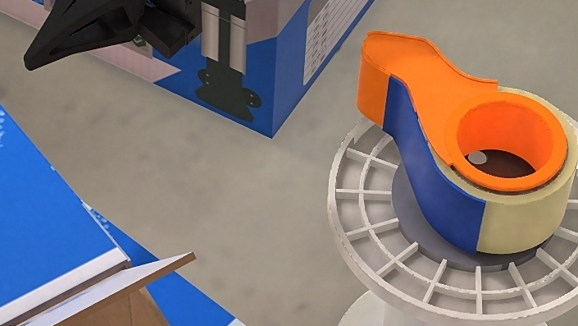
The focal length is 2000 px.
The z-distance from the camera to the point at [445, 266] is 4.2 feet.
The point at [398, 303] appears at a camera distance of 4.2 feet.
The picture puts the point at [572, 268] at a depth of 4.3 feet.
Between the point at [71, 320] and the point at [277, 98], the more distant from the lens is the point at [277, 98].
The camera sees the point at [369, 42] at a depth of 4.3 feet.
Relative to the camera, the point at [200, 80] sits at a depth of 5.3 feet.
